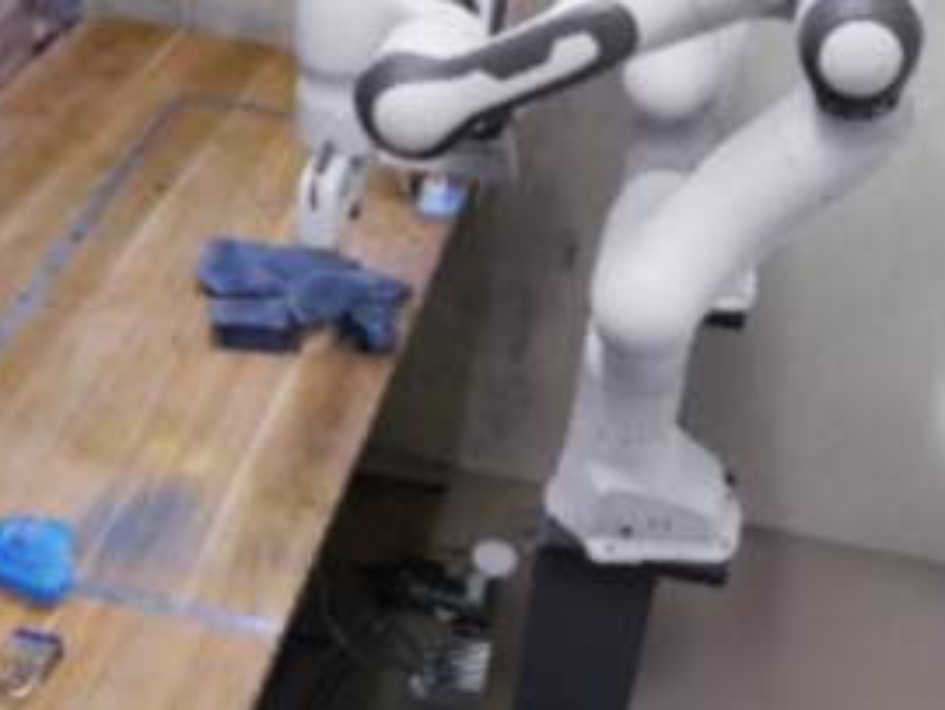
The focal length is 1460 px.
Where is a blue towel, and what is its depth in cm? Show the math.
Pixel: (264, 302)
Edges: (203, 289), (394, 314)
Size in the image = √((394 − 203)² + (314 − 289)²) = 193 px
Physical size ≈ 25.4 cm
Distance from the camera = focal length × physical size ÷ size in the image = 1460 × 25.4 ÷ 193 = 192.1 cm
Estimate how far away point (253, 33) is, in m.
2.493
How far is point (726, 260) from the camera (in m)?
1.382
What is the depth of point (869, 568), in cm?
294.1
